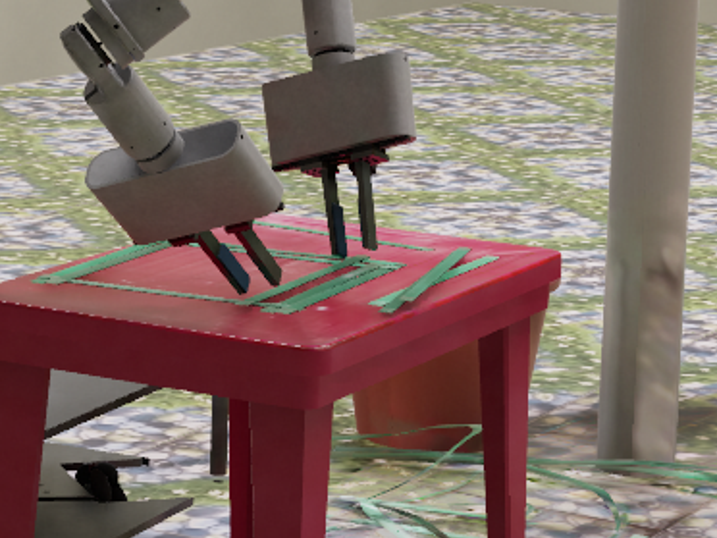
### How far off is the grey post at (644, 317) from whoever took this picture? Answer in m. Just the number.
3.83

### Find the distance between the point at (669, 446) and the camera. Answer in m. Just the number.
3.89

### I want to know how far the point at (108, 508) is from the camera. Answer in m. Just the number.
3.18

